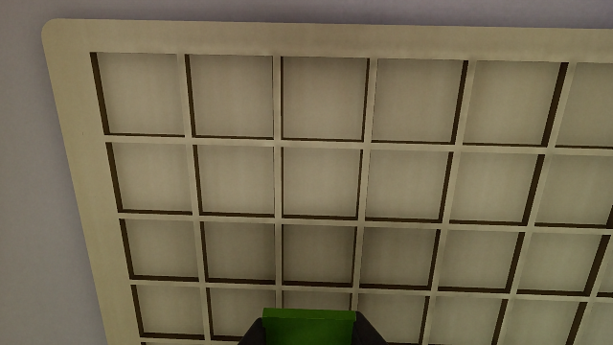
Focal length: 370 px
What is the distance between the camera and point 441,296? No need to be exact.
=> 14 cm
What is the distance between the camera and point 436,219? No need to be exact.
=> 13 cm
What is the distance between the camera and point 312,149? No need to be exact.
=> 12 cm
